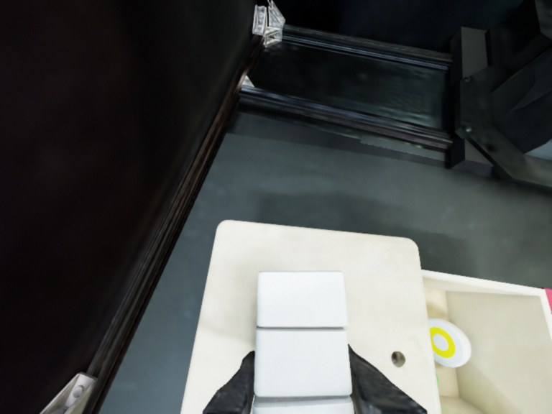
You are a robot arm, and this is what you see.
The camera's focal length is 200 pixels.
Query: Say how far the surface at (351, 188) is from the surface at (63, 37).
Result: Roughly 11.6 inches
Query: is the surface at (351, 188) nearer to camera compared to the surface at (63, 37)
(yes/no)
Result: No
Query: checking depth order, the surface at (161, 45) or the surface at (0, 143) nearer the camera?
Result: The surface at (0, 143)
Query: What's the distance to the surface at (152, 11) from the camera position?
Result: Roughly 6.7 inches
